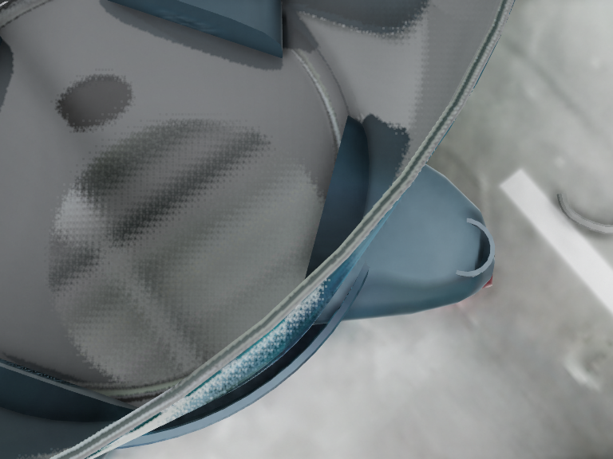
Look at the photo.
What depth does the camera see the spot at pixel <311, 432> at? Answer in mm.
around 372 millimetres
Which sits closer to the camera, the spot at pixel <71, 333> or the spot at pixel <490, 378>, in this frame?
the spot at pixel <71, 333>
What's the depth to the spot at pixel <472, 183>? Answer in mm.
around 416 millimetres
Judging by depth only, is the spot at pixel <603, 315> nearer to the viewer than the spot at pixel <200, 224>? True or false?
false
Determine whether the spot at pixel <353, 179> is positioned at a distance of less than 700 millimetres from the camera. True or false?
true
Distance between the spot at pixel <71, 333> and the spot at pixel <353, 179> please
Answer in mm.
around 179 millimetres
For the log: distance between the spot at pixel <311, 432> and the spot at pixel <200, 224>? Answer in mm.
around 154 millimetres
